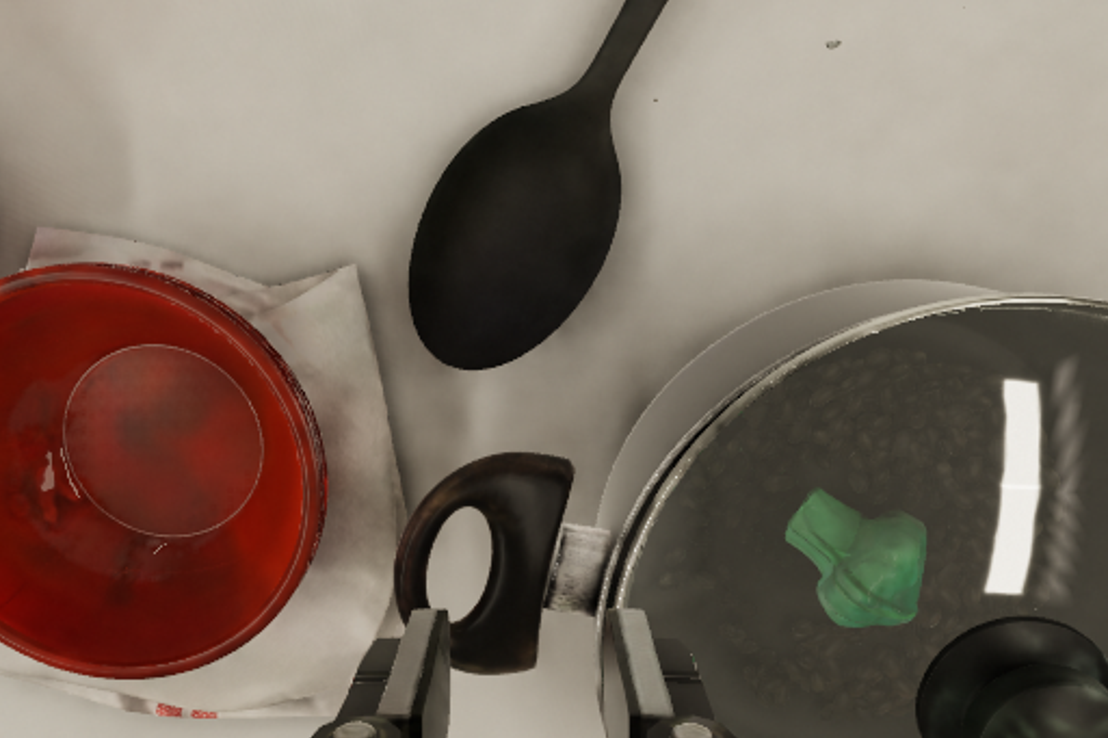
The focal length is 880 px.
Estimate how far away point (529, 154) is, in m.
0.363
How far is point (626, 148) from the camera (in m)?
0.364
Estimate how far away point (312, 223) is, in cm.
37.4
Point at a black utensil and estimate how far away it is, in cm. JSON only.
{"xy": [563, 189], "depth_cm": 36.7}
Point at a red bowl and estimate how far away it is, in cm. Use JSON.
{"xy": [159, 475], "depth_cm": 38.2}
